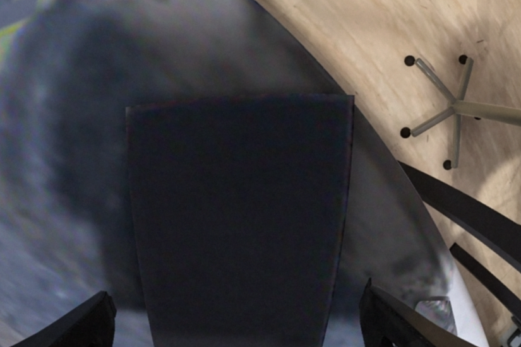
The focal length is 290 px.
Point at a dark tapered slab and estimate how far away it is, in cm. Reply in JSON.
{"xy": [246, 293], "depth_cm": 9.3}
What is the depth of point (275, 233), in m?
0.085
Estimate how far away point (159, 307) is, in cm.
9.7
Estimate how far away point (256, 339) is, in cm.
10.3
